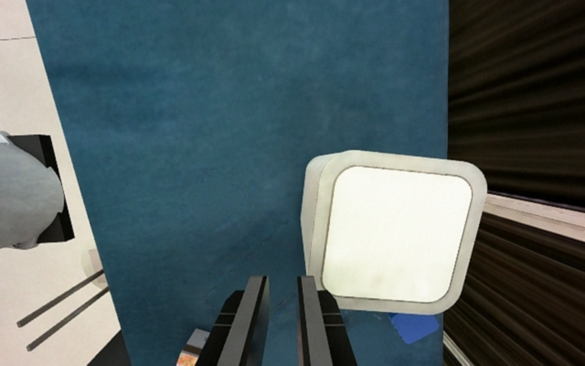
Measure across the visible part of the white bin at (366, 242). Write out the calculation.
Real size ~ 13.9 cm
Edges: (382, 311), (399, 154)
Size in the image = sqrt((399 - 382)**2 + (311 - 154)**2) = 158 px
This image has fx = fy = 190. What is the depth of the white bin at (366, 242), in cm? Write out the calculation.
Depth = focal length * real size / size in the image = 190 * 13.9 / 158 = 16.7 cm
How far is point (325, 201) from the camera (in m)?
0.15
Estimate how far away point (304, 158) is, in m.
0.31
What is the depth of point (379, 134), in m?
0.31
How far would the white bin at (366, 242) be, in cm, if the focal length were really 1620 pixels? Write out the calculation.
Depth = focal length * real size / size in the image = 1620 * 13.9 / 158 = 142.5 cm
